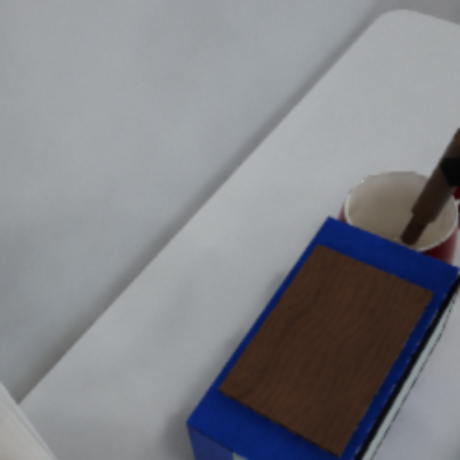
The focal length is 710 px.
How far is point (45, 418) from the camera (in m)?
0.56
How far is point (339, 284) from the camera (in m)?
0.45
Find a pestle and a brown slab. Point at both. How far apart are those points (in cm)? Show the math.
Pestle: at (438, 190), depth ≈ 46.6 cm
Brown slab: at (330, 360), depth ≈ 42.0 cm
Difference in the image plane ≈ 13.6 cm
Depth difference = 46.6 - 42.0 = 4.6 cm
Distance = √(difference in the image plane² + depth difference²) = √(13.6² + 4.6²) = 14.4 cm
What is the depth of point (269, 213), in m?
0.64
